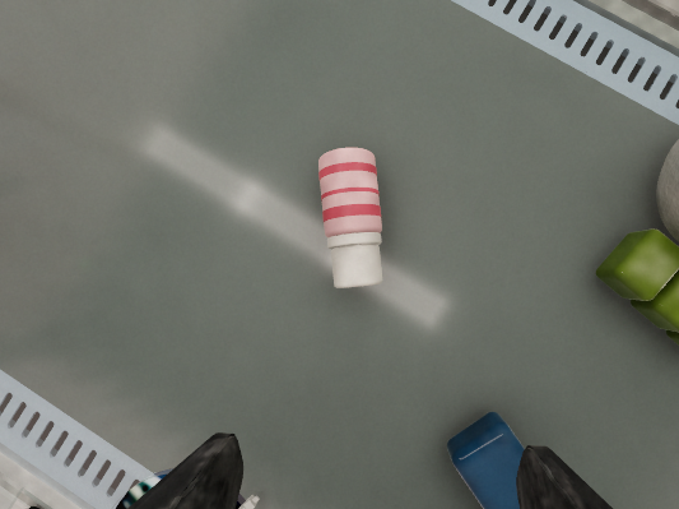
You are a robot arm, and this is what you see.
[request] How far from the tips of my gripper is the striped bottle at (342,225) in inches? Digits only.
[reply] 4
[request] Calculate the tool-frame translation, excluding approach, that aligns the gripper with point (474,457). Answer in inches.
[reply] right: 2 / down: 3
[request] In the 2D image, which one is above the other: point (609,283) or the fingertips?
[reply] Point (609,283)
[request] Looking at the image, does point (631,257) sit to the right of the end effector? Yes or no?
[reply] Yes
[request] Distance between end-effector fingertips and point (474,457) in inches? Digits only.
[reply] 4
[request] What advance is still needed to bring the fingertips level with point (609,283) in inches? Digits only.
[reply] 4
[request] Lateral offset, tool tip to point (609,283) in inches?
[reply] right: 5
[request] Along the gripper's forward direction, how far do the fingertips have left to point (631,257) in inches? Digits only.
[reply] 4
